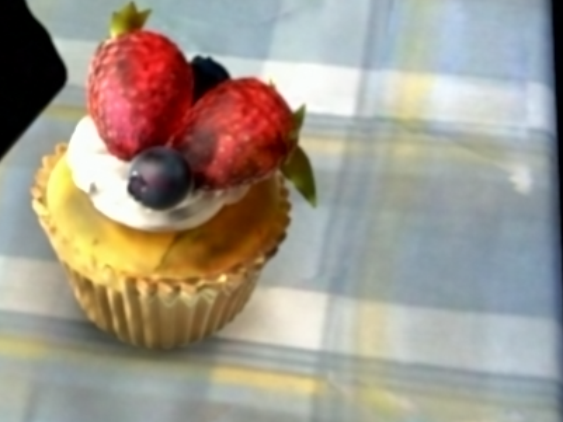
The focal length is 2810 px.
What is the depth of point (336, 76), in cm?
78.4
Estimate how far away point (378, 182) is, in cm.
75.1
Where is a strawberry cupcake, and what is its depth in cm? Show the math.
Location: (190, 215)
Endpoints: (73, 139), (276, 254)
Size in pixels = sqrt((276 - 73)^2 + (254 - 139)^2) = 233 px
Actual size ≈ 5.7 cm
Depth = focal length * actual size / size in pixels = 2810 * 5.7 / 233 = 68.7 cm
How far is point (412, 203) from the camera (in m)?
0.746
